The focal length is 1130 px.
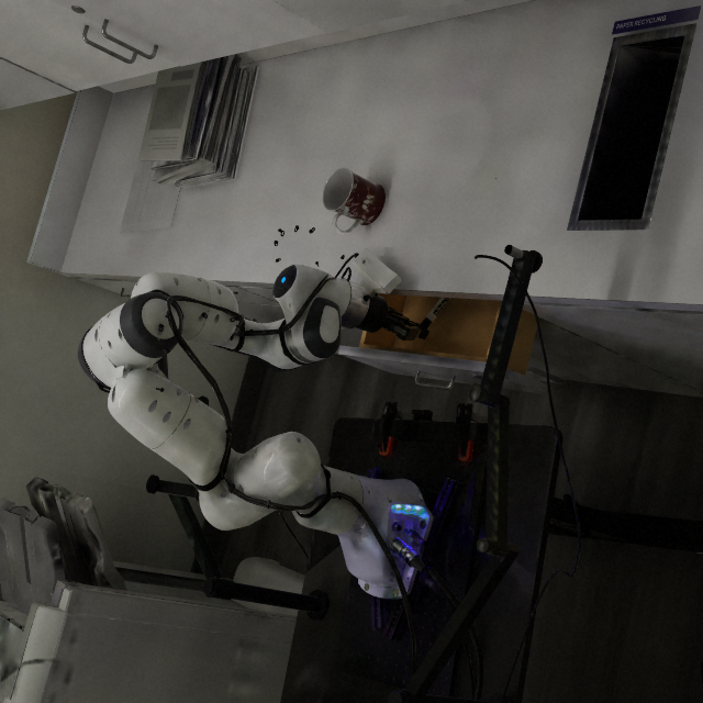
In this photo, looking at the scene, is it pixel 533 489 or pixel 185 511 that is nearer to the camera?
pixel 533 489

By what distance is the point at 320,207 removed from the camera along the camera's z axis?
97.55 inches

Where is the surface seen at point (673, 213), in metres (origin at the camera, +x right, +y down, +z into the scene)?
(0.501, -0.214, 1.759)

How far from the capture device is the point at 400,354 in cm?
222.6

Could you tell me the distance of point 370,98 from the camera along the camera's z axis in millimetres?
2446

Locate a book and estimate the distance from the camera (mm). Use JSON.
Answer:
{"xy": [174, 118], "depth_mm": 2781}

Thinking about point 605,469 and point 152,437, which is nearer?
point 152,437

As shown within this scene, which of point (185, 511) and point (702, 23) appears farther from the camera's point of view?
point (185, 511)

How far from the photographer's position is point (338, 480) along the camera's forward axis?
77.96 inches

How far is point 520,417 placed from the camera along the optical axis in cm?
303.1

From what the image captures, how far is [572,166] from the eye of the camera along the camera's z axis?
1.95 metres

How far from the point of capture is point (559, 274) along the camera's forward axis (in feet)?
6.24

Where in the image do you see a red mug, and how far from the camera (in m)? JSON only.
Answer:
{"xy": [370, 202], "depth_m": 2.289}

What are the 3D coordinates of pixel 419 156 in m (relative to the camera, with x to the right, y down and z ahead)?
(0.135, -0.391, 2.268)

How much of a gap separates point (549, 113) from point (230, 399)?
205.8 cm

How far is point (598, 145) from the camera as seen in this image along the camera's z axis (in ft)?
6.31

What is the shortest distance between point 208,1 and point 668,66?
2.920 feet

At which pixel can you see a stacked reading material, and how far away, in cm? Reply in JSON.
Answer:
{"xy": [218, 131], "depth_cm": 276.1}

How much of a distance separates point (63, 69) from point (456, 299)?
3.038ft

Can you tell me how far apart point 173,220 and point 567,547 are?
131.0 cm
